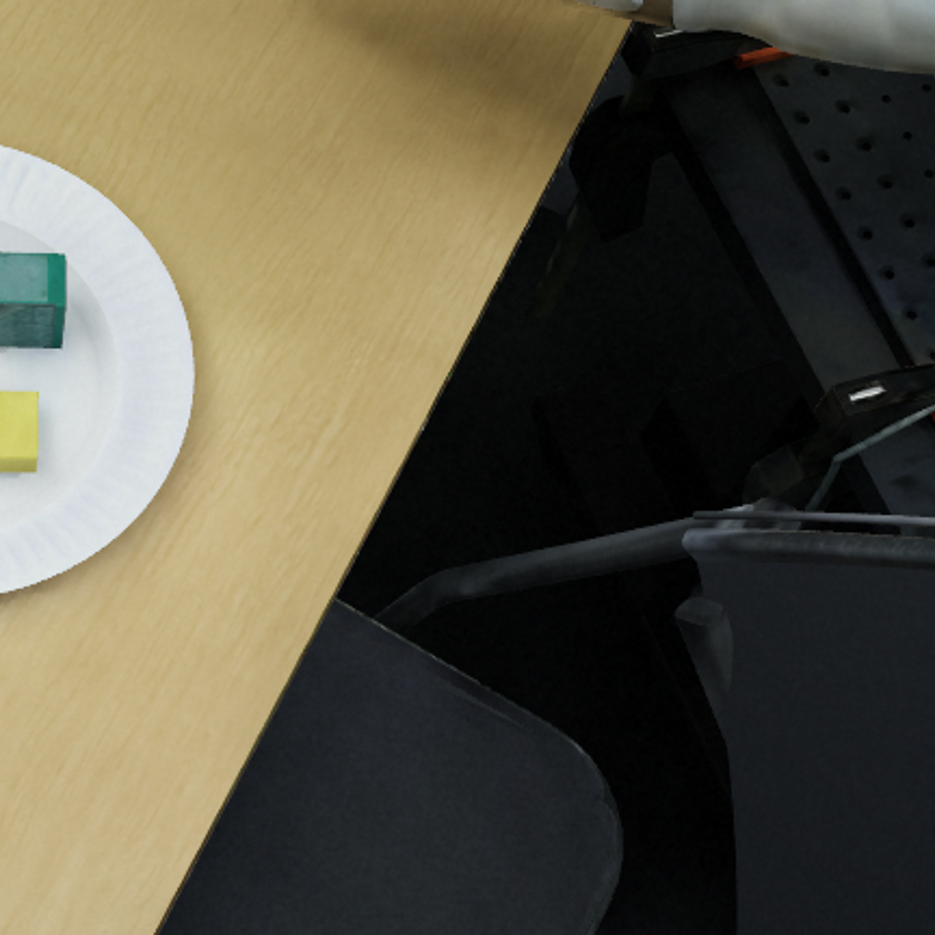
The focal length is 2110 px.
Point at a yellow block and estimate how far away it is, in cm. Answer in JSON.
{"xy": [18, 433], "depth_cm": 90.2}
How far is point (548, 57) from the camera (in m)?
1.037
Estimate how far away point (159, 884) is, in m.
0.843
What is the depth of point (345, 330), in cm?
96.0
